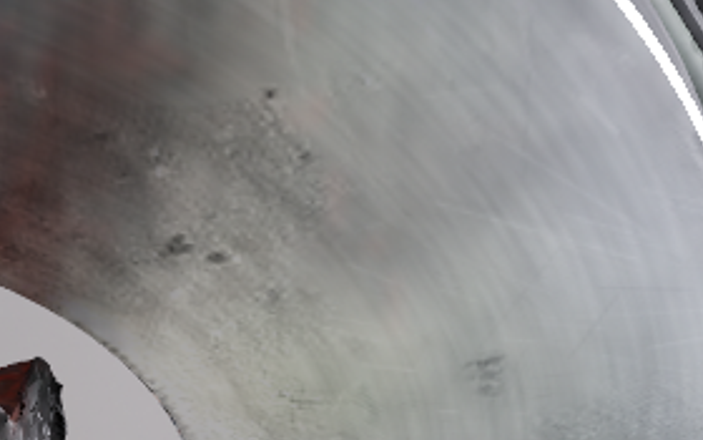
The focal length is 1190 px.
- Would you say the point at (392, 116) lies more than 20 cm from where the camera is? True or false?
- false
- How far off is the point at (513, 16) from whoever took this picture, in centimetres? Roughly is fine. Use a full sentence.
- The picture puts the point at (513, 16) at a depth of 7 cm.
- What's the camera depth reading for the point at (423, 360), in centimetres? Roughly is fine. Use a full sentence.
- From the look of it, the point at (423, 360) is 8 cm from the camera.
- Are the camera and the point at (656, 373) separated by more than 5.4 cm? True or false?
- true
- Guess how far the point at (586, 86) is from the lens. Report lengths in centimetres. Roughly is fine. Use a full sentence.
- The camera sees the point at (586, 86) at a depth of 7 cm.
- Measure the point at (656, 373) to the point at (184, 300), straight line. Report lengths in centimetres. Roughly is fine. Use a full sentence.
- The point at (656, 373) and the point at (184, 300) sit about 3 cm from each other.
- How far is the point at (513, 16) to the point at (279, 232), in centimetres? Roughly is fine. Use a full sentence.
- Measured in 3D, the distance from the point at (513, 16) to the point at (279, 232) is 2 cm.
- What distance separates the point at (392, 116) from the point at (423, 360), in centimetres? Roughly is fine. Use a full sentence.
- The estimated distance from the point at (423, 360) to the point at (392, 116) is 2 cm.
